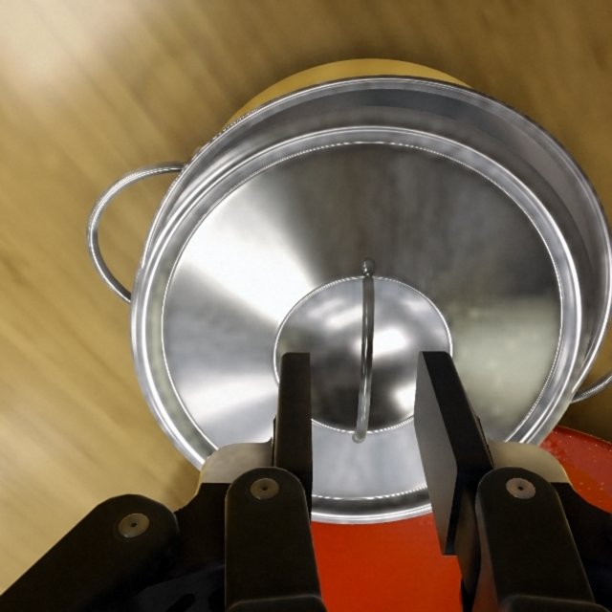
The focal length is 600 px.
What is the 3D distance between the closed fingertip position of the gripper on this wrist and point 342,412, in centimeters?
2.9

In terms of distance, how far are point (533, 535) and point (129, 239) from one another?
0.539 ft

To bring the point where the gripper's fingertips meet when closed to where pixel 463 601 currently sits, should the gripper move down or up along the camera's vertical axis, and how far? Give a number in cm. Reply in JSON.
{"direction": "down", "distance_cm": 2.9}

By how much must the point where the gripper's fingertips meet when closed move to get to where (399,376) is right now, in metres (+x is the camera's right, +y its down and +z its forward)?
(0.012, 0.000, 0.025)

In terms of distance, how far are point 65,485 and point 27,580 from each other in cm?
20.7

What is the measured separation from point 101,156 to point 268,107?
0.086 metres

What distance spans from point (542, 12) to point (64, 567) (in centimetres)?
17.8

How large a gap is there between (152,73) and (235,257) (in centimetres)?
7.3

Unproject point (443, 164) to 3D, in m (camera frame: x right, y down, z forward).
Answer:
(0.032, -0.033, 0.141)

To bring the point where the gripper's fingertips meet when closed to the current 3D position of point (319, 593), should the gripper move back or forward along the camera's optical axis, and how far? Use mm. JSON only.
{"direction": "back", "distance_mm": 60}

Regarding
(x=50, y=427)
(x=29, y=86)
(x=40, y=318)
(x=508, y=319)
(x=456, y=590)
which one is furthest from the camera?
(x=456, y=590)

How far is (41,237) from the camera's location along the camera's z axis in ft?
0.682

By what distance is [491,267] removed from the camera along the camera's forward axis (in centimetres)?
14.8

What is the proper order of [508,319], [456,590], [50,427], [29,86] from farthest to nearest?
[456,590] → [50,427] → [29,86] → [508,319]

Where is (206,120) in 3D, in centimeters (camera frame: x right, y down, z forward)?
(-3.1, -5.8, 18.7)

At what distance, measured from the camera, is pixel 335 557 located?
0.278 m

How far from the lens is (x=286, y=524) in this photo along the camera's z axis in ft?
0.276

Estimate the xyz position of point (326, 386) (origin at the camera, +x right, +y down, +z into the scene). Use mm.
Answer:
(6, 22, 162)

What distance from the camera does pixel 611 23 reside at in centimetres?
17.1

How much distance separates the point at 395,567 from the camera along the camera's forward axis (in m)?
0.281

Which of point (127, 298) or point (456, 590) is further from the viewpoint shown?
point (456, 590)

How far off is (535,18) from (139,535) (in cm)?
16.8

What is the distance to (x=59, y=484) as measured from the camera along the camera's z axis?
0.266 meters

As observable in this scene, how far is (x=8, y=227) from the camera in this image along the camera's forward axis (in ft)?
0.676

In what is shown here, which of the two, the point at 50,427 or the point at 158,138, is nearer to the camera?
the point at 158,138

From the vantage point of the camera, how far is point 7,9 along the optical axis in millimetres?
173

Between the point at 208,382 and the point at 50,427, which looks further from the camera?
the point at 50,427
